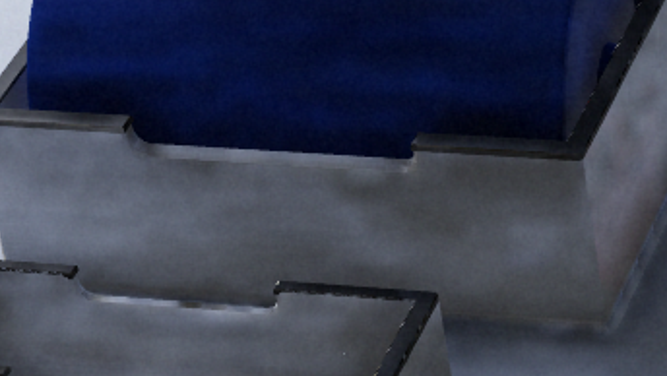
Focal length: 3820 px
Measure the spot at (346, 227) to the spot at (167, 66), straight line. Measure in mm.
~24 mm

how far away is the spot at (53, 68) from the camera in this shot
Measure in mm.
~387 mm

Give me the direct distance from the spot at (159, 41) to the spot at (507, 132). Measure in mm.
~37 mm

Find the distance between the spot at (167, 66) and the camera. Measure in mm.
~383 mm

Where along the depth axis is the spot at (159, 41), counting from the camera? Measure in mm.
~383 mm

What's the range from the camera to the spot at (111, 330)? Measure in mm.
~377 mm

How far is the spot at (346, 227) from where the picture was taken? Measure in mm.
~380 mm

